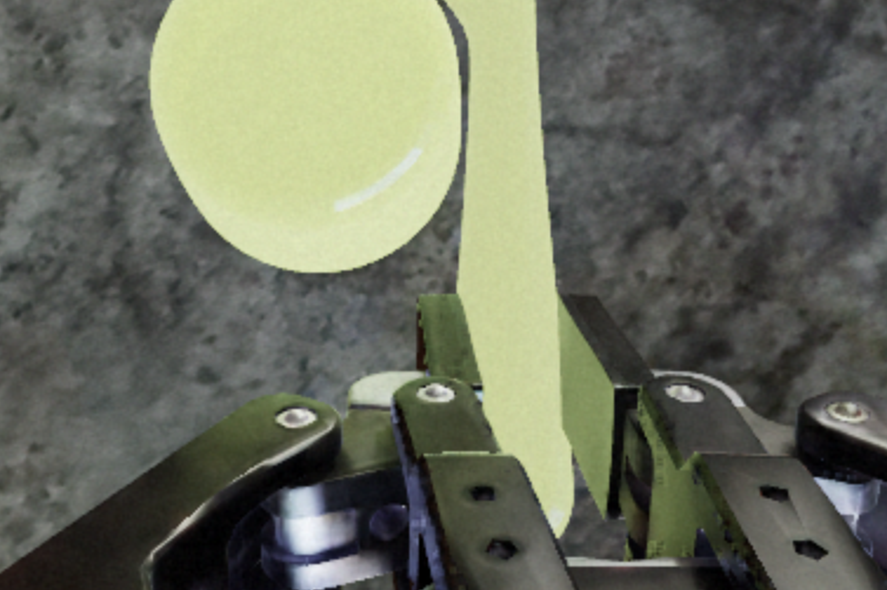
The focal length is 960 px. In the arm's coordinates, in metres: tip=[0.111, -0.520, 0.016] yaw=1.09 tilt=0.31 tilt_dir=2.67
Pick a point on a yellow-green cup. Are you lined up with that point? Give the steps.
Yellow-green cup: at (252, 104)
Where the gripper would land: (453, 315)
Error right in the picture ≈ -0.045 m
Error up in the picture ≈ 0.044 m
Picture right, in the arm's axes = (cos(yaw), sin(yaw)) = (cos(1.09), sin(1.09)) = (0.462, 0.887)
Picture up, in the arm's axes = (-sin(yaw), cos(yaw)) = (-0.887, 0.462)
Move = error right × picture right + error up × picture up = -0.045 × (0.462, 0.887) + 0.044 × (-0.887, 0.462) = (-0.060, -0.020) m
Goal = tip + move = (0.111, -0.520) + (-0.060, -0.020) = (0.051, -0.540) m
Distance to move = √((-0.060)² + (-0.020)²) = 0.063 m
Lined up (within 0.02 m)? 0.063 ≥ 0.02, so no
